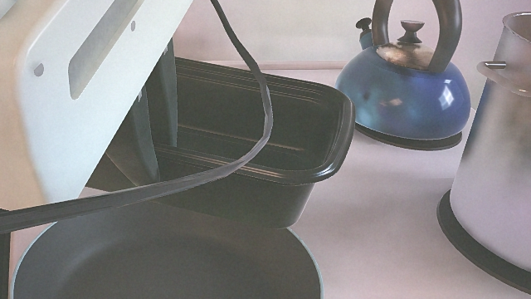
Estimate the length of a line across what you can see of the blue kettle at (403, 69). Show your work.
Actual size ≈ 17.8 cm
Opposite edges: (341, 69), (459, 69)
Apparent size = 459 - 341 = 118 px
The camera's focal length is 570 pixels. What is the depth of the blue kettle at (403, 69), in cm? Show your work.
Depth = focal length × actual size / apparent size = 570 × 17.8 / 118 = 86.0 cm
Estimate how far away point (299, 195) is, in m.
0.336
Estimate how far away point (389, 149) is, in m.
0.840
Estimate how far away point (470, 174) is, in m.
0.633
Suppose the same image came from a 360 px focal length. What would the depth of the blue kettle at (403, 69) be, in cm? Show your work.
Depth = focal length × actual size / apparent size = 360 × 17.8 / 118 = 54.3 cm
